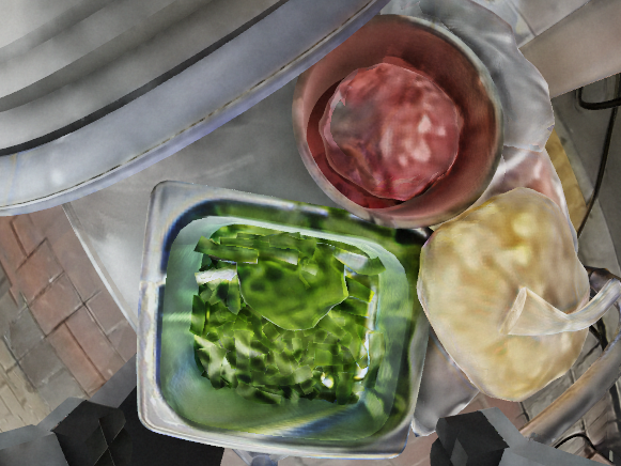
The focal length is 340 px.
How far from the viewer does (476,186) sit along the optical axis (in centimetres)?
16.5

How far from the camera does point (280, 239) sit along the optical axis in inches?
6.91

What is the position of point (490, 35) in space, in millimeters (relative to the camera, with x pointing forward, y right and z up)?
(157, 106, 115)

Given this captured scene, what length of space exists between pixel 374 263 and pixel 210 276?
0.093 m

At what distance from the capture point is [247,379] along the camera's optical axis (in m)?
0.204

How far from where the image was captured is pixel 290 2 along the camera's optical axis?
0.070 metres

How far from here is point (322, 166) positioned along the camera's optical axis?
22.8cm

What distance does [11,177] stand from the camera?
71mm

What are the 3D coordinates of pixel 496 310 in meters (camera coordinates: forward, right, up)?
(0.148, 0.092, -0.039)

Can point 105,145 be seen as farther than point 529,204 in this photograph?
No

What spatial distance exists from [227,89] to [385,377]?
18.9 centimetres

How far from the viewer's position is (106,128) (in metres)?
0.071

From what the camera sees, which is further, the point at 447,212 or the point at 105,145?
the point at 447,212

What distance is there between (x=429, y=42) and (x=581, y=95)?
2.255 feet

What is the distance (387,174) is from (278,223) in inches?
2.71

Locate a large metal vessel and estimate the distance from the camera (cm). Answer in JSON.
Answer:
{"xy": [82, 174], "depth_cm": 7.1}

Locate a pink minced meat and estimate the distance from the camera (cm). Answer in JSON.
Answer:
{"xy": [370, 145], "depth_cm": 18.6}

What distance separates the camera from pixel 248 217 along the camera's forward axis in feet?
0.543
